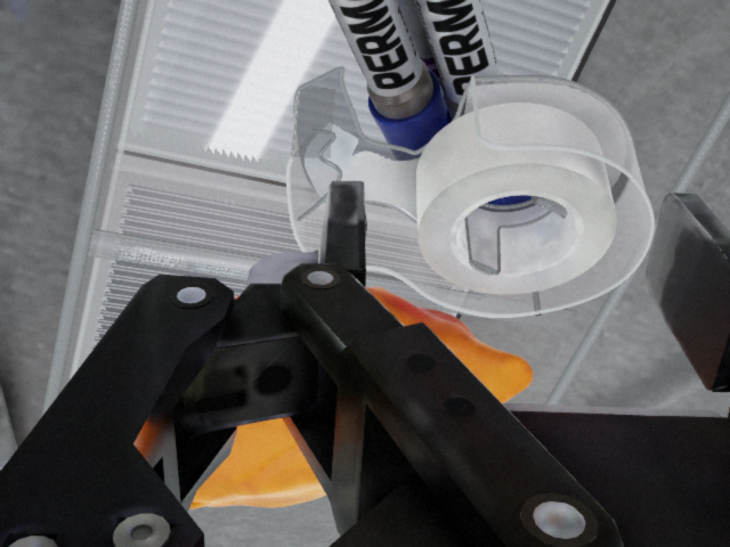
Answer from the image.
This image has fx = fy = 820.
Let me check the distance from the small clear tape dispenser located at (412, 202) to pixel (268, 354).
1. 30.7 centimetres 2. 56.5 centimetres 3. 16.7 centimetres 4. 9.1 centimetres
4.
Let me check the distance from pixel (98, 108) to pixel (680, 497).
1. 10.3 centimetres 2. 16.7 centimetres 3. 6.4 centimetres
2.
Let me check the distance from pixel (169, 353) to pixel (192, 443).
1. 2.3 centimetres 2. 5.1 centimetres 3. 7.4 centimetres 4. 3.4 centimetres
1.
Let me check the distance from pixel (549, 190) to pixel (306, 416).
1. 7.4 centimetres 2. 1.8 centimetres 3. 4.6 centimetres 4. 2.8 centimetres
1.
Between pixel (306, 416) and the small clear tape dispenser located at (412, 202), what's closest to the camera?
1. the small clear tape dispenser located at (412, 202) 2. pixel (306, 416)
2.
At what distance from the camera does pixel (169, 353) appear?
1. 5.1 centimetres 2. 10.4 centimetres 3. 2.5 centimetres
2.
What's the depth to pixel (98, 108)?
1. 44.3 centimetres 2. 20.5 centimetres
2.
